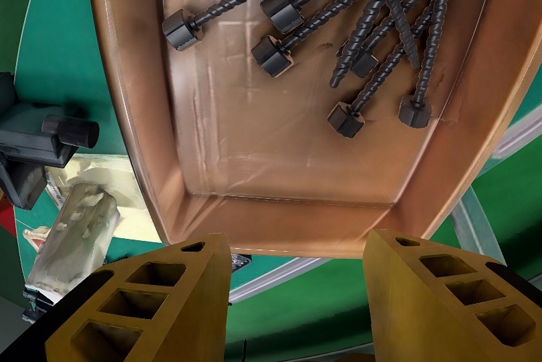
- How far ahead of the fingertips, along the gripper's axis, is the rod @ (339, 71)?
- 103 mm forward.
- How far ahead of the fingertips is the black clamp assembly, measured along the gripper's pointing direction?
- Estimated 108 mm.
- What's the spacing between the jaw tips and the black rod @ (186, 25)?
- 145 mm from the fingertips.
- Given the gripper's current pointing direction, how far ahead of the fingertips is the surface at (349, 123)?
- 132 mm.
- How far is the black clamp assembly laterally from where the fingertips are?
- Roughly 234 mm to the left.
- Relative to where the hand is now, is the surface at (101, 215) left or right?
- I'm going with left.
- What is the Euclidean distance from the gripper fingertips to the surface at (228, 164)?
- Roughly 193 mm.
